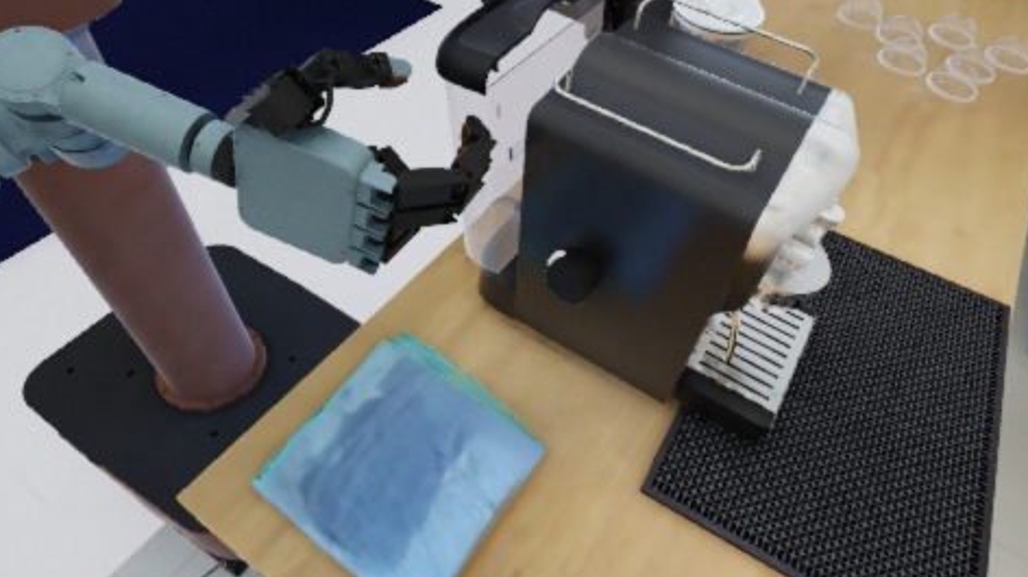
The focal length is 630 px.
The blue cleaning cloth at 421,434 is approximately 20.0cm in width.
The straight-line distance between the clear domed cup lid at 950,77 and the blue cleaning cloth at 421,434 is 102.8cm.
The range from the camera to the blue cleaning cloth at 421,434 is 58.7cm.
